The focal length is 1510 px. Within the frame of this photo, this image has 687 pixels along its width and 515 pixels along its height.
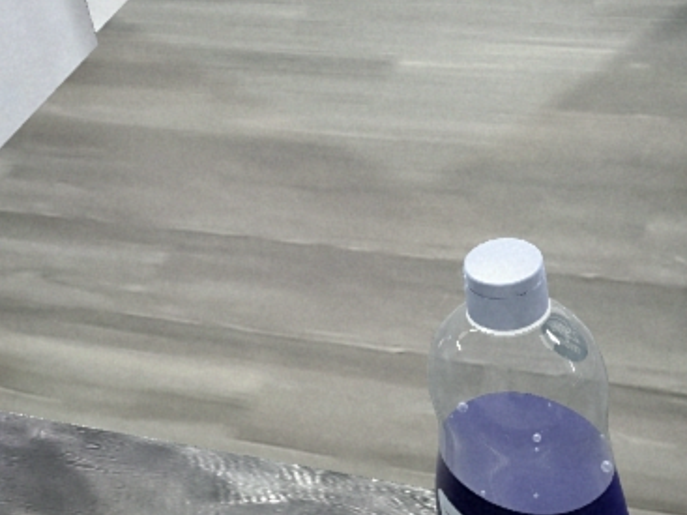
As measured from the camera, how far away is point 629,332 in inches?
87.88

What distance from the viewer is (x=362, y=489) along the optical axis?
0.837 metres

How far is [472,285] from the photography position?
0.539m

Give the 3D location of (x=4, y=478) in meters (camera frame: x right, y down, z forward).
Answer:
(-0.202, 0.132, 0.890)

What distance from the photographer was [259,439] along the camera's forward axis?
7.126ft

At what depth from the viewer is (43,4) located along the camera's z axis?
0.293 metres

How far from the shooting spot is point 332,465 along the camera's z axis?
2.106m

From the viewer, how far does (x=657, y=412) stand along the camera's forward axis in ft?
6.855

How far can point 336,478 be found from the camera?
0.848 metres

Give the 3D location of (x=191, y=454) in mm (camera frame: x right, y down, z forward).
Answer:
(-89, 116, 882)

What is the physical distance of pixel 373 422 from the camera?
2163 millimetres
